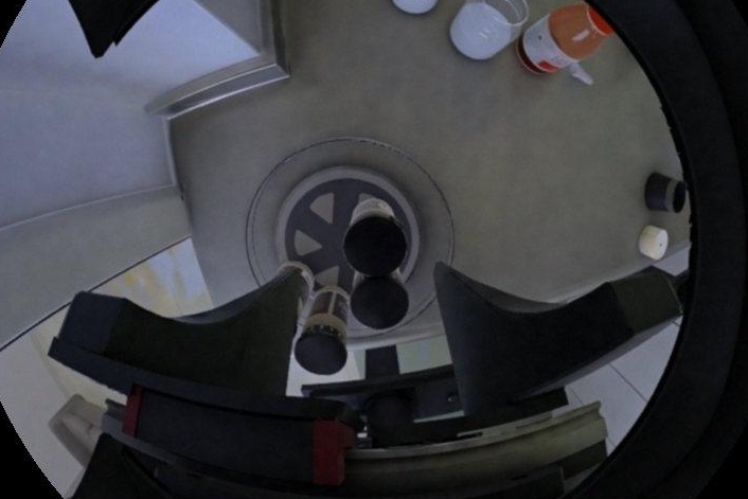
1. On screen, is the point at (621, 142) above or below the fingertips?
above
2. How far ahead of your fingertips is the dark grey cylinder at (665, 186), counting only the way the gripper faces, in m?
0.12
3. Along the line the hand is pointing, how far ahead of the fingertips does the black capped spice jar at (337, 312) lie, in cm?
3
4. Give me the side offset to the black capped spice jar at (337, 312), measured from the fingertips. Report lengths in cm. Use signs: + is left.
3
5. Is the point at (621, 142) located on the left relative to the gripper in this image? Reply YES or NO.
NO
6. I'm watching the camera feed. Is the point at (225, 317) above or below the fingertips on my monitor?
below
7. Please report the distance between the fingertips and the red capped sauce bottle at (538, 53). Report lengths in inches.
11
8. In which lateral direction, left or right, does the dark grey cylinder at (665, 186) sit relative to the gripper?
right
